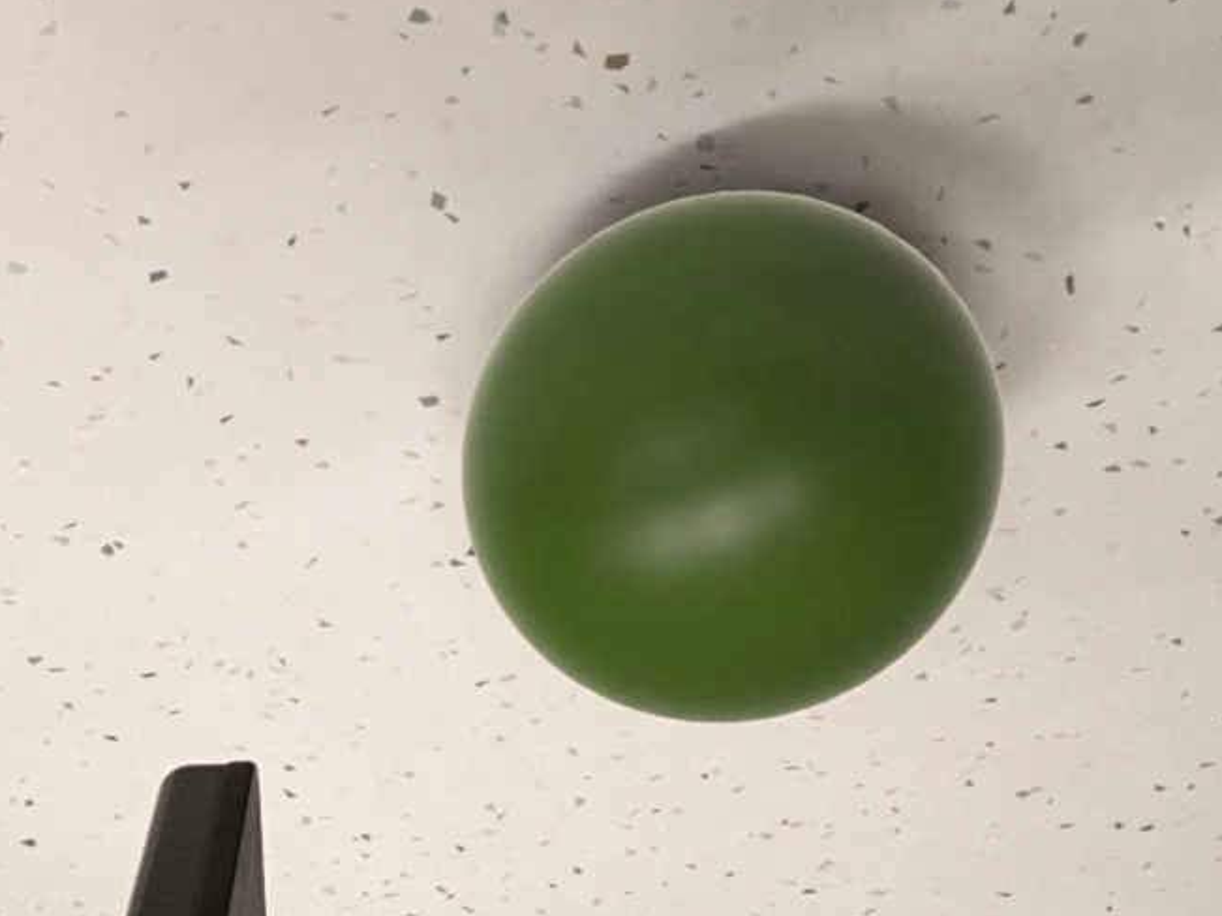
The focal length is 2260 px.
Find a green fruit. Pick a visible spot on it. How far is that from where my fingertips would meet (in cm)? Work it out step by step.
Where the fingertips would meet: pixel (850, 776), depth ~ 16.9 cm
Green fruit: pixel (693, 537), depth ~ 23.2 cm
Forward = object depth - fingertip depth = 23.2 - 16.9 = 6.3 cm
Right of the fingertips ~ -0.6 cm
Down from the fingertips ~ -1.1 cm
Distance = sqrt(forward**2 + right**2 + down**2) = sqrt(6.3**2 + (-0.6)**2 + (-1.1)**2) = 6.4 cm
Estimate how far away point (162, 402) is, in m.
0.293
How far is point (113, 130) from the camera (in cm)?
25.9
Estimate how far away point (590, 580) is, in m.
0.239
